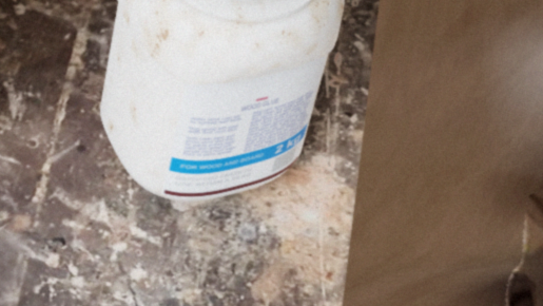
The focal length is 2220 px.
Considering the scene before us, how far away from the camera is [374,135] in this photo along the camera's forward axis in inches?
87.28

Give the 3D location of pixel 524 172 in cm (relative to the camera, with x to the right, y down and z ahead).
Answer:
(23.9, 1.8, 209.8)

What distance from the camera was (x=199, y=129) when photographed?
1.327 m

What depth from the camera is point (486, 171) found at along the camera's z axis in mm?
2121

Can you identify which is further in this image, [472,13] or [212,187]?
[472,13]

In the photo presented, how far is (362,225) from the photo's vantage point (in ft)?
7.184

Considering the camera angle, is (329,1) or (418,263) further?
(418,263)

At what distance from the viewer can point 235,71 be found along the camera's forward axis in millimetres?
1284

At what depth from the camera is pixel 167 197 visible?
1.380 m

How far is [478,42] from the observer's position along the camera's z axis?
2165 millimetres

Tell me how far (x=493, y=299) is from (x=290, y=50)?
0.723m

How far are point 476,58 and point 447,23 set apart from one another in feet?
0.146

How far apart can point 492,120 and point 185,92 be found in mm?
876

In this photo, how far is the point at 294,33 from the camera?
128.3 centimetres

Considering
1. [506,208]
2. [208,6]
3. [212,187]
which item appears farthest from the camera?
[506,208]

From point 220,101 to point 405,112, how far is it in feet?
2.975

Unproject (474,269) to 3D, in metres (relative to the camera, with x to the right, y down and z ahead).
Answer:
(0.187, 0.107, 2.045)
